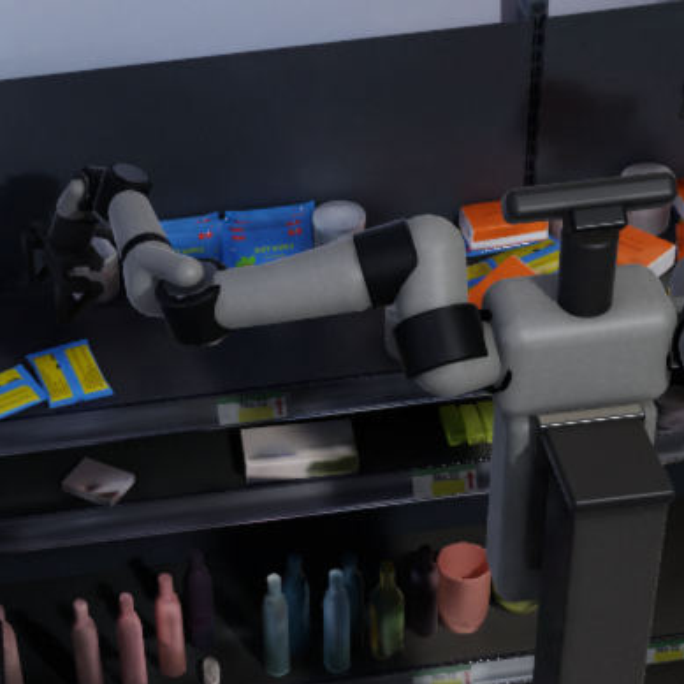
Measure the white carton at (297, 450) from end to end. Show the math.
True span ≈ 15.7 cm
Edges: (242, 456), (354, 445)
Span in pixels = √((354 - 242)² + (456 - 445)²) = 113 px
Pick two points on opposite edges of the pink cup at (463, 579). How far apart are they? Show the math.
True span ≈ 13.8 cm
Edges: (463, 543), (463, 632)
Span in pixels = 632 - 543 = 89 px
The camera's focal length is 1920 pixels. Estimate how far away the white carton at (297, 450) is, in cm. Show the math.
Distance = focal length × true span / span in pixels = 1920 × 15.7 / 113 = 266.8 cm
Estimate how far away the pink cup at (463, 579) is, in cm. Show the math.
Distance = focal length × true span / span in pixels = 1920 × 13.8 / 89 = 297.7 cm
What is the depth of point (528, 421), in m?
2.118
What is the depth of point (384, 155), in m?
2.708
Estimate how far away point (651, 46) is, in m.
2.642
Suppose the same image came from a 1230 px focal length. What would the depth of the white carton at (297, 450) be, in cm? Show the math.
Distance = focal length × true span / span in pixels = 1230 × 15.7 / 113 = 170.9 cm
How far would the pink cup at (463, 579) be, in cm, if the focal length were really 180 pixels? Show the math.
Distance = focal length × true span / span in pixels = 180 × 13.8 / 89 = 27.9 cm
